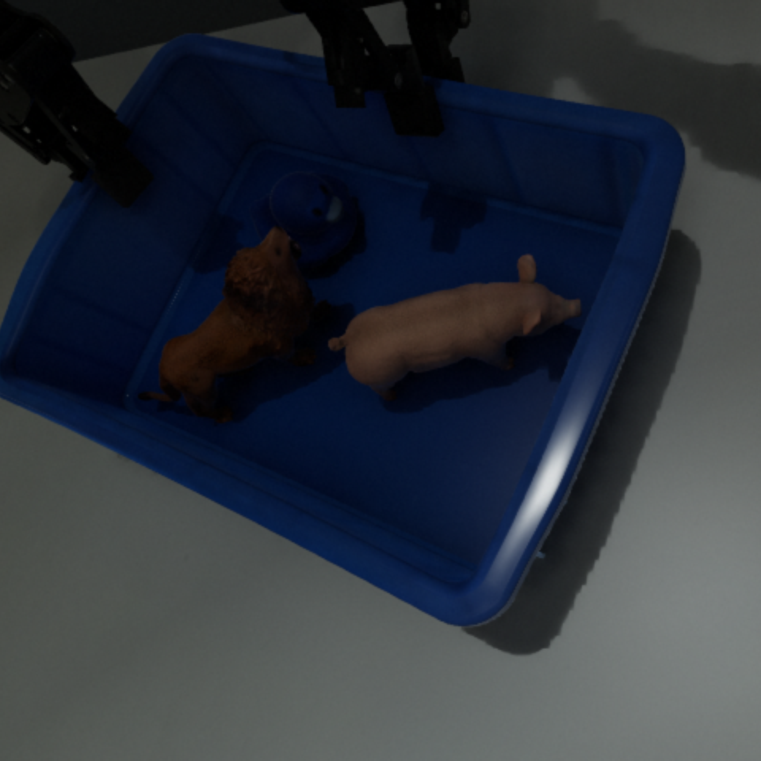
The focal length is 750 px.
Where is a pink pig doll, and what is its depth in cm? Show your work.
Position in the image: (382, 328)
Endpoints: (349, 370), (562, 296)
Size in pixels = sqrt((562 - 349)^2 + (370 - 296)^2) = 225 px
Physical size ≈ 8.7 cm
Depth = focal length * physical size / size in pixels = 750 * 8.7 / 225 = 29.0 cm
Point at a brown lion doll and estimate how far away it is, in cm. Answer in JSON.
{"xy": [249, 289], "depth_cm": 28.5}
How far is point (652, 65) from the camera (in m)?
0.35
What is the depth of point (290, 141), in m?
0.38
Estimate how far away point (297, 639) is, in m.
0.32
